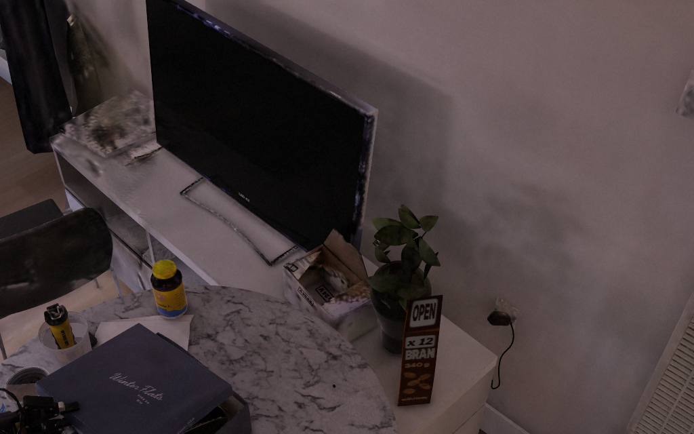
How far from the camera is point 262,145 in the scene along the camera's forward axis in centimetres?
231.1

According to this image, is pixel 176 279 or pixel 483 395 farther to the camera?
pixel 483 395

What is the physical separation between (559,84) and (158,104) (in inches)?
55.94

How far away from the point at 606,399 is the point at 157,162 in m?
1.66

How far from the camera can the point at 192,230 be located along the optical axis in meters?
2.50

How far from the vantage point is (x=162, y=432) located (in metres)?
1.55

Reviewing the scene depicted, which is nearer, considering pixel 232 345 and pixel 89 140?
pixel 232 345

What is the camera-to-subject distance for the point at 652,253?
1837 mm

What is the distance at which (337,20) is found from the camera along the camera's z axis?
218.1cm

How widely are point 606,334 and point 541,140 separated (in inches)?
22.53

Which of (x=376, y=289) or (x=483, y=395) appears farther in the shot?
(x=483, y=395)

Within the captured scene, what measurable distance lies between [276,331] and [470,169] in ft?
2.21

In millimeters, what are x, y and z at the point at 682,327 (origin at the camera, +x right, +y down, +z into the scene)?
(723, 238, 1685)

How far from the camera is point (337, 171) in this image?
2.11 metres

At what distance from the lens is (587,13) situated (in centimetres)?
164.1

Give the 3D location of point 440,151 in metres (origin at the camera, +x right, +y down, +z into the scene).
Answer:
(0.258, -0.181, 2.162)

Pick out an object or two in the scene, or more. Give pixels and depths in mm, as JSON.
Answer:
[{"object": "television", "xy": [314, 154], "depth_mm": 2152}, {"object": "shoe box lid", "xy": [128, 366], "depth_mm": 1696}, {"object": "chair", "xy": [62, 253], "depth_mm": 2342}, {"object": "potted plant", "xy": [410, 279], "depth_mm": 1900}, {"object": "jar", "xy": [171, 291], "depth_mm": 1987}, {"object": "flat mottled slab", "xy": [115, 114], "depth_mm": 2913}]

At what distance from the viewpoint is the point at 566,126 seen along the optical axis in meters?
1.82
